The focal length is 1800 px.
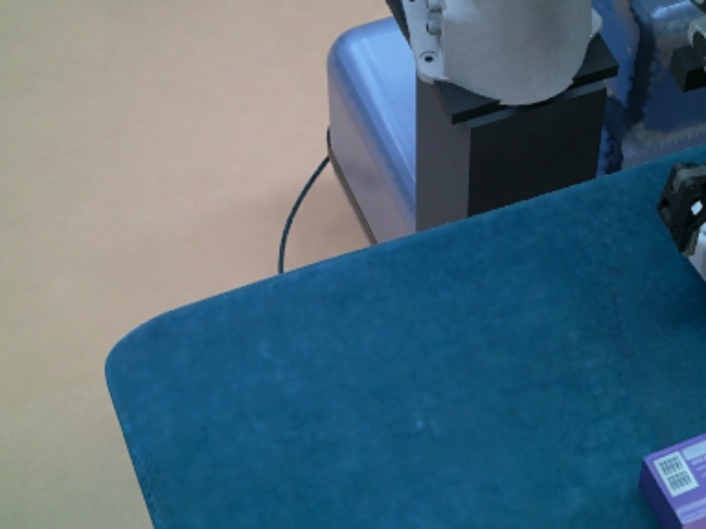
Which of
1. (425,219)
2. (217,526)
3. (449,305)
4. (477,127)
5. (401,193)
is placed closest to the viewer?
(217,526)

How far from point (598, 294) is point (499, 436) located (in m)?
0.168

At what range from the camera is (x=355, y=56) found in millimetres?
2192

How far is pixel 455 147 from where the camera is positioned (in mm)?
1750

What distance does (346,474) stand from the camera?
57.44 inches

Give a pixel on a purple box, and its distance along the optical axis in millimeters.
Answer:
(675, 482), 1395 millimeters

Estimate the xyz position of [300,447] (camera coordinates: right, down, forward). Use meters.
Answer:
(-0.043, 0.149, 1.475)

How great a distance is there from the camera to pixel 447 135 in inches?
69.38

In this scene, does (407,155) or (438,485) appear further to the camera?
(407,155)

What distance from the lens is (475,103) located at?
1.674m

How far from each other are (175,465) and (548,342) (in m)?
0.331

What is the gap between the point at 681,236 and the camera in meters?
1.470

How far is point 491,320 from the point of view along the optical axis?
5.067 ft

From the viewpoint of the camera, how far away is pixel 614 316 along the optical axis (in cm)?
154.3

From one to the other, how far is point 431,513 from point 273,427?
15.2 cm

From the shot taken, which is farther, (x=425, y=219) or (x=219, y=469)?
(x=425, y=219)

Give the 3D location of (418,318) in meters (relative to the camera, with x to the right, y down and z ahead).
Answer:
(0.056, 0.047, 1.548)

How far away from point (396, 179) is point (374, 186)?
8.7cm
